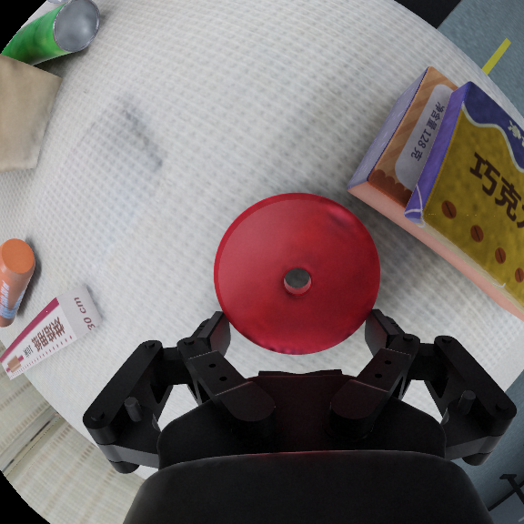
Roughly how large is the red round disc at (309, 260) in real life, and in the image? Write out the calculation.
True size ~ 9.2 cm
Endpoints: (238, 331), (355, 215)
Size in the image = sqrt((355 - 238)**2 + (331 - 215)**2) = 165 px
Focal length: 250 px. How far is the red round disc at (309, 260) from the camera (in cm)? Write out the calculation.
Distance = focal length * true size / size in the image = 250 * 9.2 / 165 = 13.9 cm
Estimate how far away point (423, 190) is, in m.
0.10
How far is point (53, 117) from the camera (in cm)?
14.4
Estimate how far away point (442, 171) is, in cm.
9.1
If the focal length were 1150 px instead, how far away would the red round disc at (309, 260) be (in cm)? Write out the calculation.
Distance = focal length * true size / size in the image = 1150 * 9.2 / 165 = 64.1 cm
